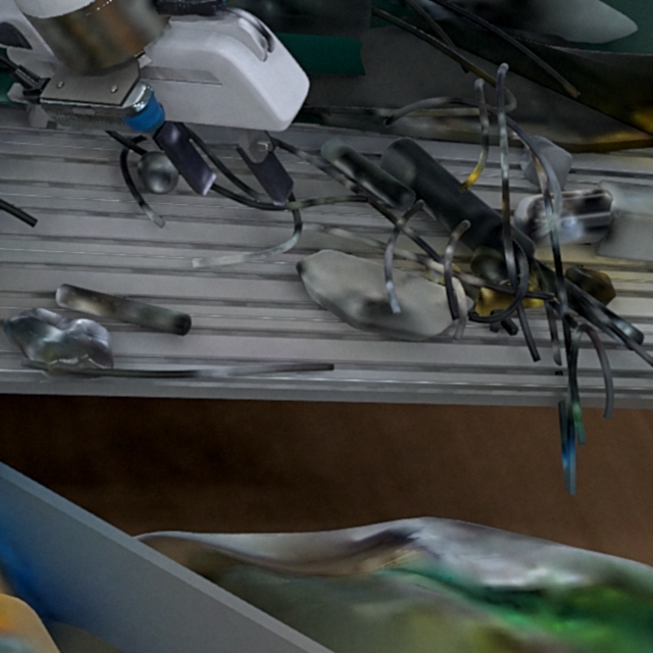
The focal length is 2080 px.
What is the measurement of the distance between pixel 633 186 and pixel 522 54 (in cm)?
21.3

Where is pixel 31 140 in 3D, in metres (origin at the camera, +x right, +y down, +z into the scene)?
(-0.213, -0.134, 1.498)

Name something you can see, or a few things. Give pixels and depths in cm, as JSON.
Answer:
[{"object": "dark bar", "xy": [110, 304], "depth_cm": 136.3}, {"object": "crumpled foil", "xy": [67, 338], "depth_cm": 131.4}]

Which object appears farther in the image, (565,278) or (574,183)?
(574,183)

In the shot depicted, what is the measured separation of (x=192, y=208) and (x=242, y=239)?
0.044 m

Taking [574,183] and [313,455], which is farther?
[313,455]

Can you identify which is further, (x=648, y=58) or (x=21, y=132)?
(x=648, y=58)

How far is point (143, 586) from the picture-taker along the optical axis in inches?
49.35

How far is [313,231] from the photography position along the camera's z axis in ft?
4.816

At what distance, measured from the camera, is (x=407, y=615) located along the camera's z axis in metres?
1.370

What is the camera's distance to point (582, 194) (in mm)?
1562

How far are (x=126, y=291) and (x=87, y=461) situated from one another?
89.4cm

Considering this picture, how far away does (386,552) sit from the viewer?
4.646ft

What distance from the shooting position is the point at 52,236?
142.6cm

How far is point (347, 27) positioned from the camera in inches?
62.57

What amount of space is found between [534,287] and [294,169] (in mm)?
203

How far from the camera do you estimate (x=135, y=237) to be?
1448 mm

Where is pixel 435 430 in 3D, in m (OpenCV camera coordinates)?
(0.129, 0.123, 2.474)
